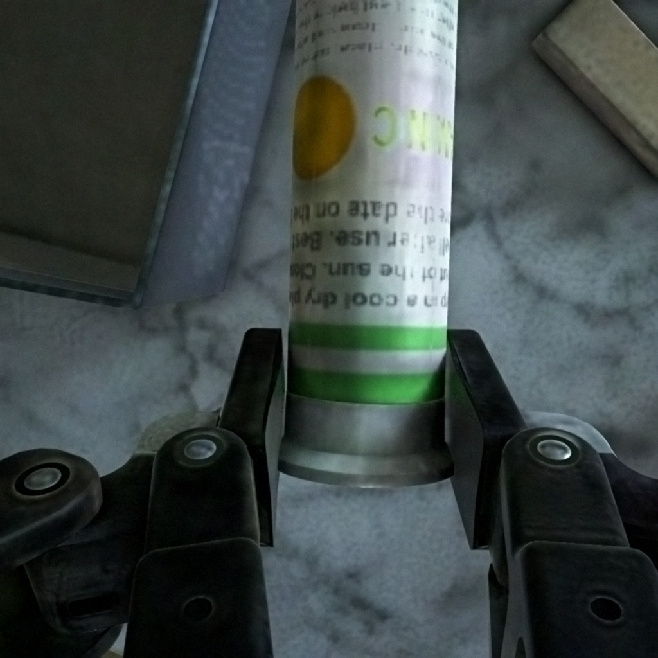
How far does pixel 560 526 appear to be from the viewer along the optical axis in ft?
0.24

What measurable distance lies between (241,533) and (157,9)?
229 millimetres

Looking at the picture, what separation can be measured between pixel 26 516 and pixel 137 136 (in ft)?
0.66

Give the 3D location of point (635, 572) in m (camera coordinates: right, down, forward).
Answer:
(0.028, 0.022, 0.060)

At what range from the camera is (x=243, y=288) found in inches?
10.13

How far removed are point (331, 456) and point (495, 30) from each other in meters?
0.20

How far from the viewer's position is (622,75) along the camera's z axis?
0.776 feet

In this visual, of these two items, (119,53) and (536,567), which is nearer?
(536,567)

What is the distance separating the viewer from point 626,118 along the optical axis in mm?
238

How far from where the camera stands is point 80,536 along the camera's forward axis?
0.263ft

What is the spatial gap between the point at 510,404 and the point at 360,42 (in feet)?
0.20

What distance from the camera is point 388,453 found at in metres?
0.11

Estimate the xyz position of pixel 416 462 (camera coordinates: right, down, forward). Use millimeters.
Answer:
(14, 22, 109)

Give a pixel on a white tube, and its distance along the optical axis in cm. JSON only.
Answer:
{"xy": [344, 279], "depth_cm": 10.8}

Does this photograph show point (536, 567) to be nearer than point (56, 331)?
Yes

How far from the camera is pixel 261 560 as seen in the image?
63mm

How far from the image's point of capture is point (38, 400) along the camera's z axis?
0.26 m

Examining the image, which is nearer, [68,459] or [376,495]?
[68,459]
